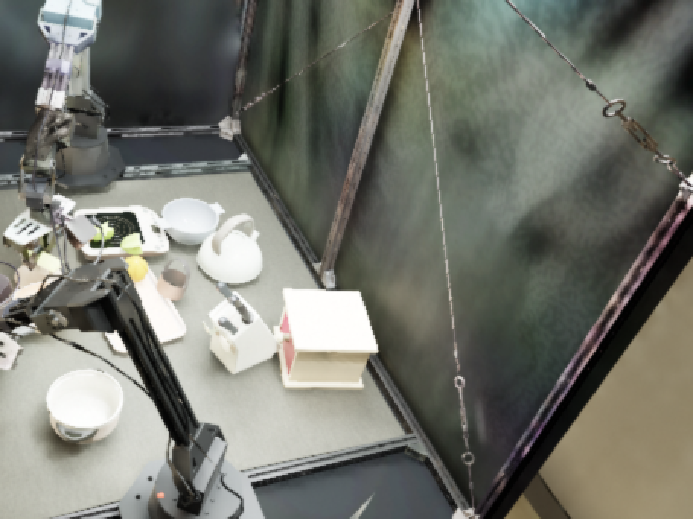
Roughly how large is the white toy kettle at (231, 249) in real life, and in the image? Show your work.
Real span ~ 12.7 cm
Edges: (198, 255), (258, 245)
Span in pixels = sqrt((258 - 198)**2 + (255 - 245)**2) = 61 px
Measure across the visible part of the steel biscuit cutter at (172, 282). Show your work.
Real span ~ 8.5 cm
Edges: (166, 298), (183, 259)
Span in pixels = sqrt((183 - 166)**2 + (298 - 259)**2) = 43 px
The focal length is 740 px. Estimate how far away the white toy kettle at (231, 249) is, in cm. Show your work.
Distance = focal length * real span / span in pixels = 740 * 12.7 / 61 = 154.1 cm
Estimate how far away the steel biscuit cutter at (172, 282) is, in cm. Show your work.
Distance = focal length * real span / span in pixels = 740 * 8.5 / 43 = 146.3 cm
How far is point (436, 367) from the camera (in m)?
1.25
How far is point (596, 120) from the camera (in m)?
0.89
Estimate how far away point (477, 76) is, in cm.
107.2
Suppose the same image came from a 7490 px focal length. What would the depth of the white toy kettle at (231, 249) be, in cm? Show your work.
Distance = focal length * real span / span in pixels = 7490 * 12.7 / 61 = 1559.4 cm
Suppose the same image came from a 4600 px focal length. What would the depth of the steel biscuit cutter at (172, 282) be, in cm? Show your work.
Distance = focal length * real span / span in pixels = 4600 * 8.5 / 43 = 909.3 cm
